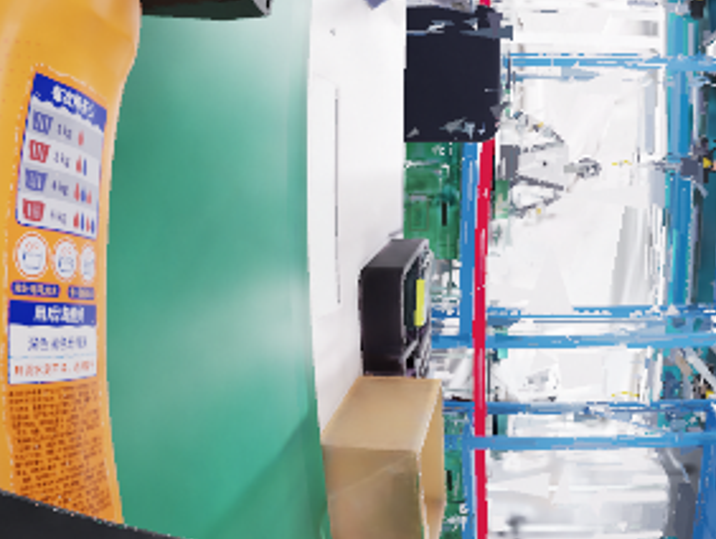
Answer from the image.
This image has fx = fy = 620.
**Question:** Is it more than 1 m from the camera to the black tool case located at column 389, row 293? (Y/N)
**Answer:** N

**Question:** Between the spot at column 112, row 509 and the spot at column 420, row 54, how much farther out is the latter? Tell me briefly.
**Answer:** 1.586 m farther.

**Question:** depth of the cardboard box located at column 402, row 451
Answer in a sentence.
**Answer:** It's about 0.658 m away.

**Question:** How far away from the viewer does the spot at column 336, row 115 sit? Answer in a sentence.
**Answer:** It's roughly 0.750 m from the lens.

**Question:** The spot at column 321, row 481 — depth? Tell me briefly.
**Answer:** Looks like 0.658 m.

